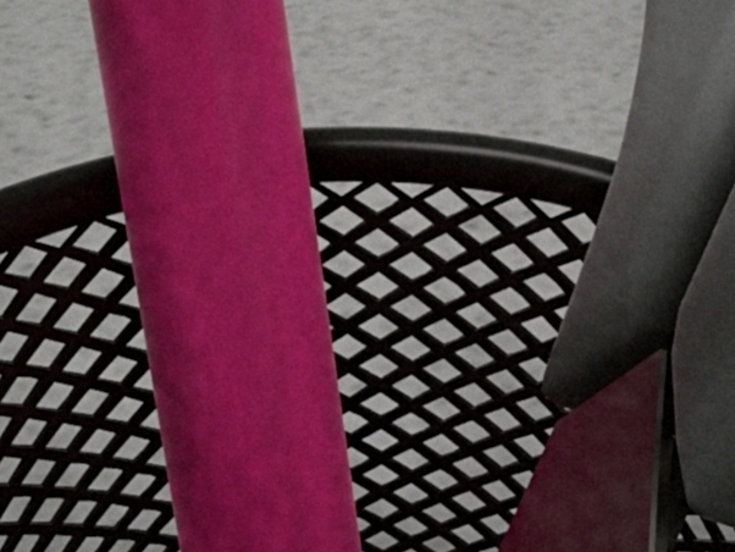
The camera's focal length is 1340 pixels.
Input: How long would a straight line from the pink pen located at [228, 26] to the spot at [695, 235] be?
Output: 3.9 centimeters
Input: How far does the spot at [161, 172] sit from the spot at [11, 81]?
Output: 34.2 centimeters
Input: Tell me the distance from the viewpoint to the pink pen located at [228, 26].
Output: 10.5 centimeters
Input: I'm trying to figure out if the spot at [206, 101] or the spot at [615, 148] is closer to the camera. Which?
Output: the spot at [206, 101]
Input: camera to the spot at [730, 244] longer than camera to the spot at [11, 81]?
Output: no
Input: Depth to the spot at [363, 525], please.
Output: 26.3 centimeters
